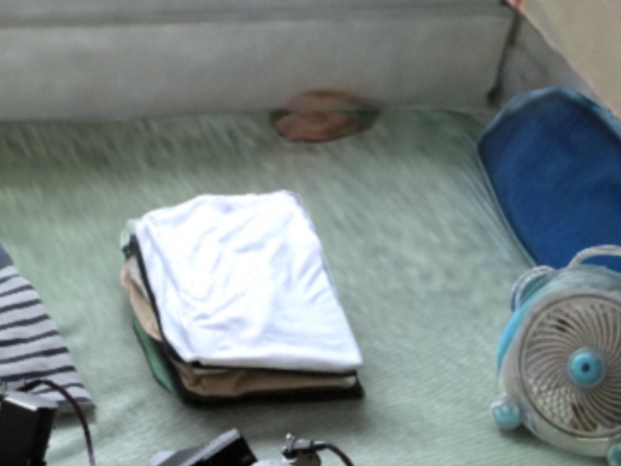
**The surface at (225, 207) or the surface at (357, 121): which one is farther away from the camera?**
That's the surface at (357, 121).

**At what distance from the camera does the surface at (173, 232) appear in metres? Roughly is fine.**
Somewhere near 3.2 meters.

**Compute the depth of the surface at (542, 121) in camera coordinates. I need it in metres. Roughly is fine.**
About 3.7 meters.

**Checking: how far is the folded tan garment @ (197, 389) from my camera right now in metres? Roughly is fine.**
It's about 3.1 meters away.

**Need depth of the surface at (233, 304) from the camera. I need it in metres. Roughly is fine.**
3.1 meters from the camera.

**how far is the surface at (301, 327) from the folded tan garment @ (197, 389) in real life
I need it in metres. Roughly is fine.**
0.2 meters or so.

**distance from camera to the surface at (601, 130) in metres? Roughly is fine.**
The surface at (601, 130) sits about 3.6 meters away.

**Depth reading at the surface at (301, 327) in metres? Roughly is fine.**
About 3.1 meters.

